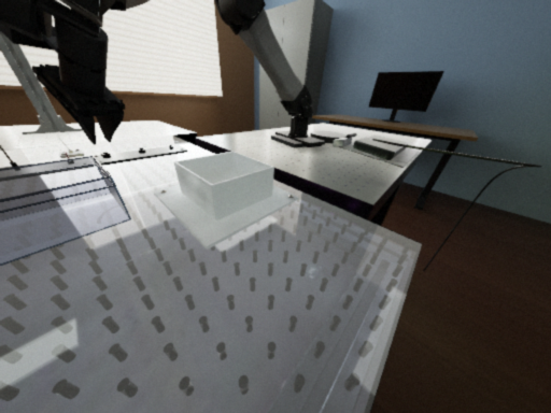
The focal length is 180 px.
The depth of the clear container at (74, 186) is 0.181 meters.
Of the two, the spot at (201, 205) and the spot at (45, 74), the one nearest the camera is the spot at (201, 205).
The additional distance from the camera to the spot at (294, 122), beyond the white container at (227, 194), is 0.360 meters.
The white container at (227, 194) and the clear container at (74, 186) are 0.152 meters apart.
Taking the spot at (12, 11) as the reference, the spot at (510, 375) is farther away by 0.492 meters.
